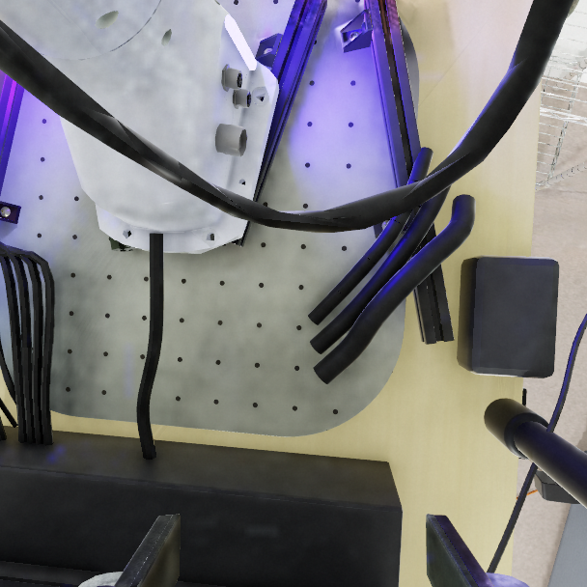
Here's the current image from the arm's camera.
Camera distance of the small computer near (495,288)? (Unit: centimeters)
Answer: 32.6 cm, roughly.
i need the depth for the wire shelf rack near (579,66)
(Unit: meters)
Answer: It's about 1.207 m away.
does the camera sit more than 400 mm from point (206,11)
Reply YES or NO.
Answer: NO
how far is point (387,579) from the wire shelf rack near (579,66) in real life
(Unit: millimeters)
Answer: About 1553 mm.
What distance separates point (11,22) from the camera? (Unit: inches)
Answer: 7.6 in from the camera.
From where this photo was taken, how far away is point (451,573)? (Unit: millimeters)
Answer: 112 mm.
